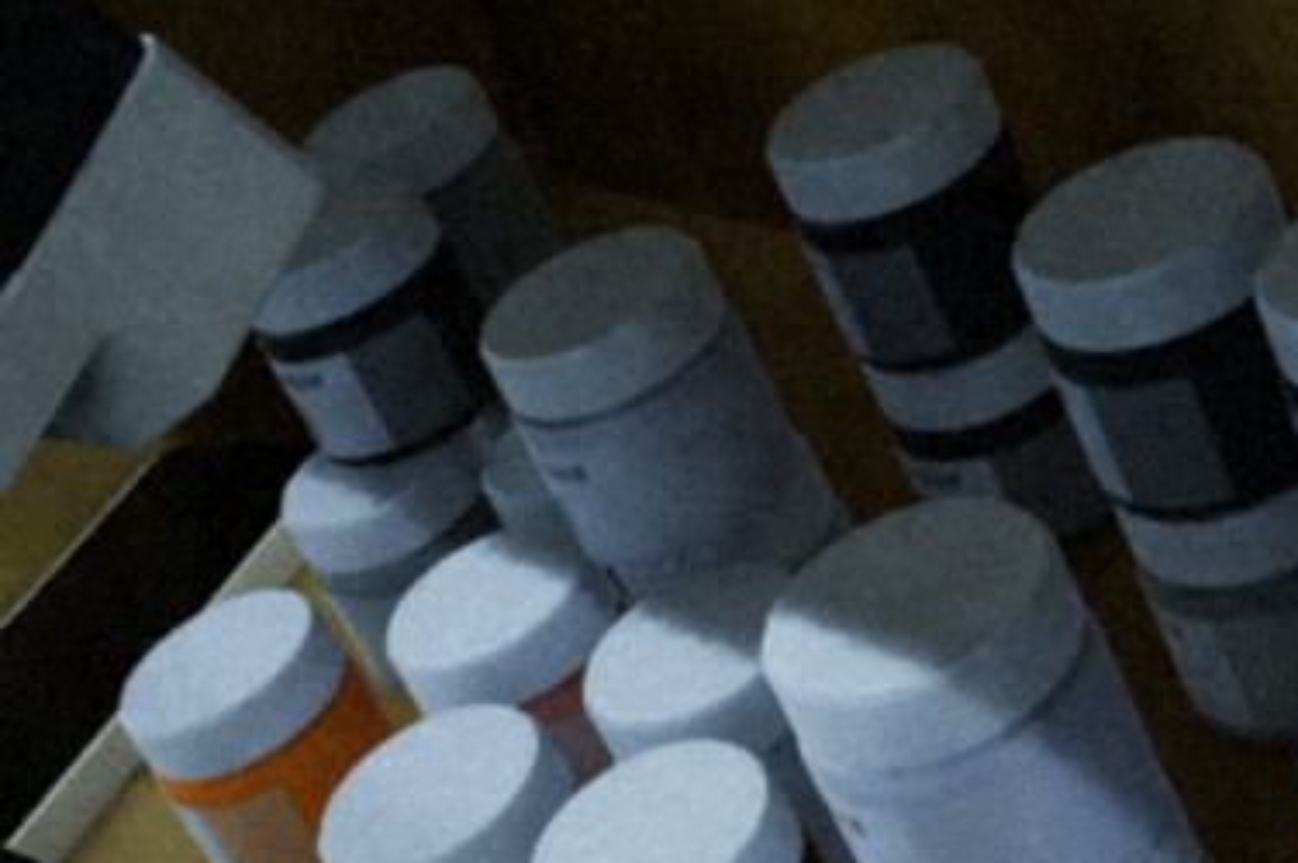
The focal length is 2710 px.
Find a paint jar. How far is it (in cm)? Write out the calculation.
Location: (640, 485)
Endpoints: (561, 507), (776, 396)
Size in pixels = sqrt((776 - 561)^2 + (507 - 396)^2) = 242 px
True size ≈ 4.7 cm
Depth = focal length * true size / size in pixels = 2710 * 4.7 / 242 = 52.6 cm
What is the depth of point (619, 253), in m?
0.525
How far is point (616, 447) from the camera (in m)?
0.509
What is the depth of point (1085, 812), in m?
0.391
